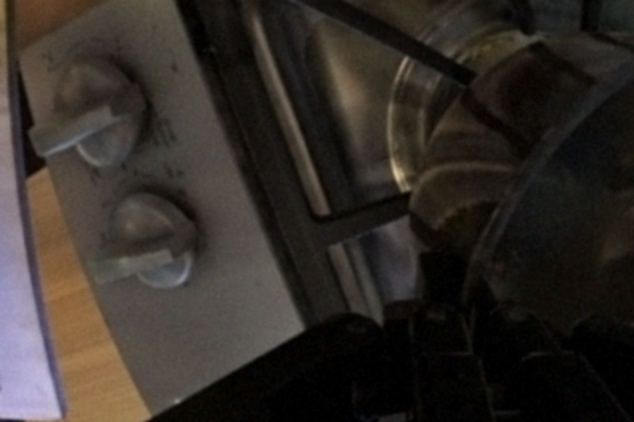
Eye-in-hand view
Compute the depth of the range knob near 161,257 in camera coordinates. Answer in cm.
25.4
Could you work out how far sideways the hand needs to shift to line up with the range knob near 161,257 in cm?
left 11.3
